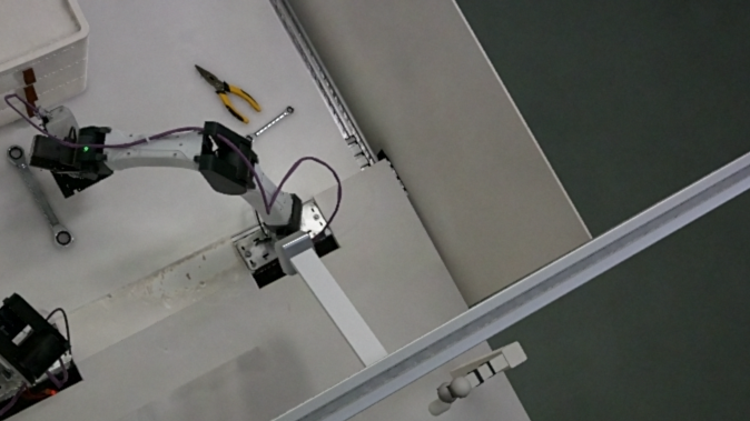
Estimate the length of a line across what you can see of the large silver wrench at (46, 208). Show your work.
Real size ≈ 24.2 cm
Opposite edges: (12, 145), (68, 247)
Size in pixels = sqrt((68 - 12)^2 + (247 - 145)^2) = 116 px
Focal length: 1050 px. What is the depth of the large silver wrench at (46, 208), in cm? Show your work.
Distance from the camera = focal length * real size / size in pixels = 1050 * 24.2 / 116 = 219.1 cm
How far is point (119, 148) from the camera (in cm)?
184.5
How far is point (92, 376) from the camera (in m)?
2.115
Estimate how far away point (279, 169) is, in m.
2.304
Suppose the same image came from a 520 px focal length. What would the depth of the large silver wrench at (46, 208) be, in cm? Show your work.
Distance from the camera = focal length * real size / size in pixels = 520 * 24.2 / 116 = 108.5 cm
